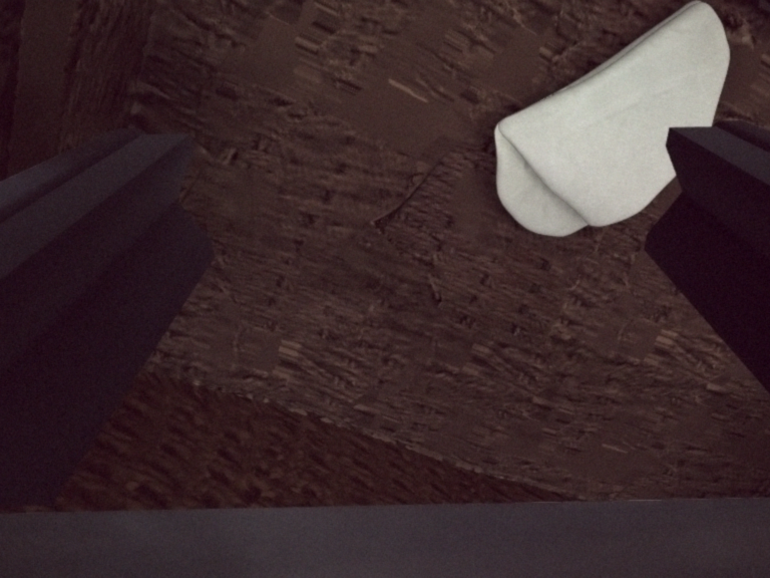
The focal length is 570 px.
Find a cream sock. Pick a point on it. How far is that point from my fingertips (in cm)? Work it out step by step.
Where the fingertips would meet: pixel (427, 171), depth: about 10.7 cm
Cream sock: pixel (602, 172), depth: about 22.2 cm
Forward = object depth - fingertip depth = 22.2 - 10.7 = 11.5 cm
Right of the fingertips: about 7.1 cm
Down from the fingertips: about -2.4 cm
Distance = sqrt(forward^2 + right^2 + down^2) = sqrt(11.5^2 + 7.1^2 + (-2.4)^2) = 13.7 cm
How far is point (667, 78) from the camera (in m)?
0.214
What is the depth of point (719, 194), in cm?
7.9
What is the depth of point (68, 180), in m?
0.070
